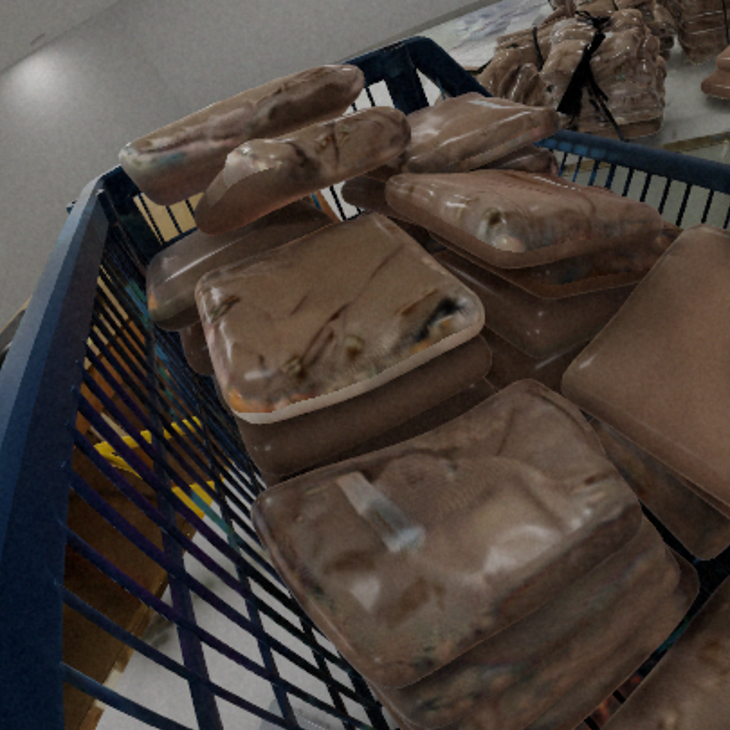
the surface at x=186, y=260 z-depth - 14.2 inches
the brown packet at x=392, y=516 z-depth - 8.8 inches
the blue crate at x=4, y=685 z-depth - 2.7 inches
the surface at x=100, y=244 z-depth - 12.1 inches
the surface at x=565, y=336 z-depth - 11.4 inches
